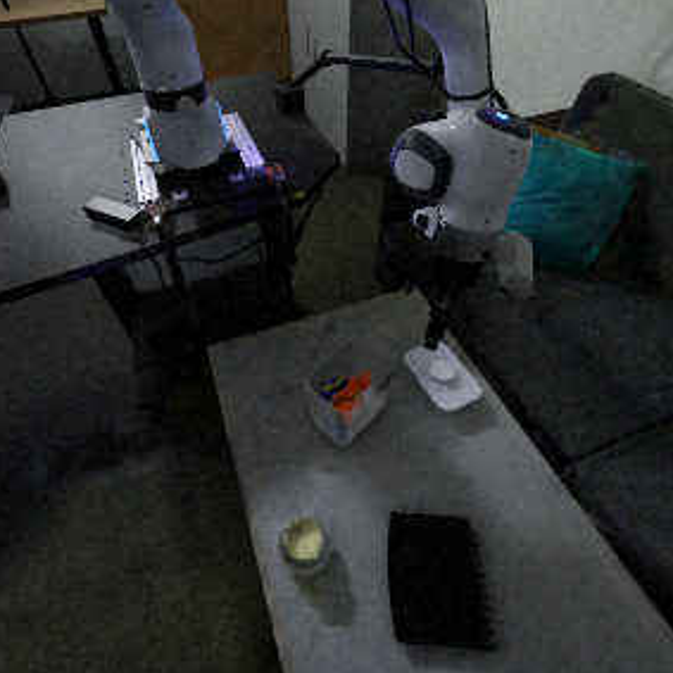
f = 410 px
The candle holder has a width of 7.8 centimetres.
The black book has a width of 14.1 centimetres.
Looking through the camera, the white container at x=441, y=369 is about 85.6 centimetres away.
